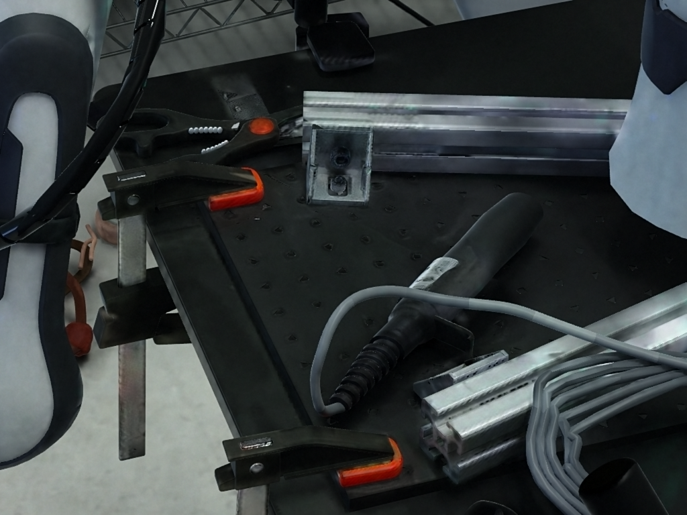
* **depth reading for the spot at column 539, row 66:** 1.81 metres
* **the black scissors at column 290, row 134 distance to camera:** 1.73 metres
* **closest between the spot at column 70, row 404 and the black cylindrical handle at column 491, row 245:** The spot at column 70, row 404
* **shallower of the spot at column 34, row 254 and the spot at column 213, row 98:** The spot at column 34, row 254
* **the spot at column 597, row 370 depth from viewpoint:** 1.47 metres
